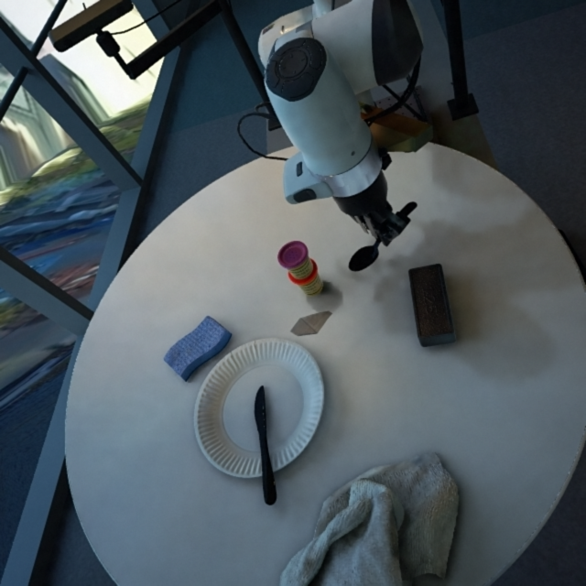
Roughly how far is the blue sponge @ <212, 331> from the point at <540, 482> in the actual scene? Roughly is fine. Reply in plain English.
~0.54 m

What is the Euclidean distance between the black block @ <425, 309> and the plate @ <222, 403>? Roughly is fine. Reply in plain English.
Best guess: 0.36 m.

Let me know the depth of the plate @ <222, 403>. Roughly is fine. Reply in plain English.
Roughly 0.80 m from the viewpoint.

